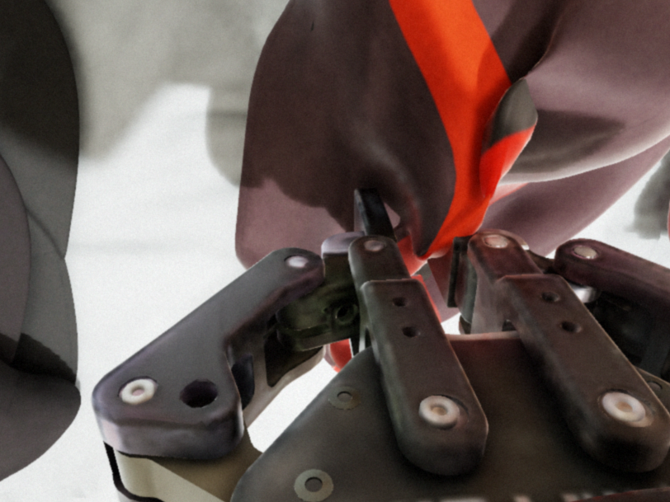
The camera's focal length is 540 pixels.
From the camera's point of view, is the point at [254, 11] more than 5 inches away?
yes
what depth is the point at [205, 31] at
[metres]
0.208 metres
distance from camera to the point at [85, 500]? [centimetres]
28.9 centimetres
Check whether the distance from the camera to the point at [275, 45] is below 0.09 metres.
no
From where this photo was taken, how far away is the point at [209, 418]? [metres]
0.079 metres
